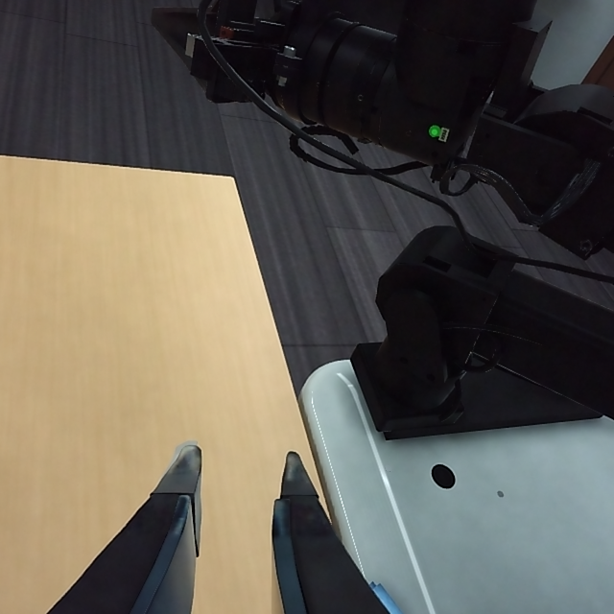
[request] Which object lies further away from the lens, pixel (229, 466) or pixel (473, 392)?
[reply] pixel (473, 392)
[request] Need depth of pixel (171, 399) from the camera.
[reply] Approximately 39.6 cm.
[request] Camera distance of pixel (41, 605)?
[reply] Roughly 29.5 cm.
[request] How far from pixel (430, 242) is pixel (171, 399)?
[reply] Roughly 20.2 cm in a straight line.
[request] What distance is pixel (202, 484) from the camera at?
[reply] Estimated at 36.3 cm.
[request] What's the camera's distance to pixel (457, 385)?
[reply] Somewhere near 40.1 cm.
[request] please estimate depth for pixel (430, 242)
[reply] Estimated at 36.9 cm.
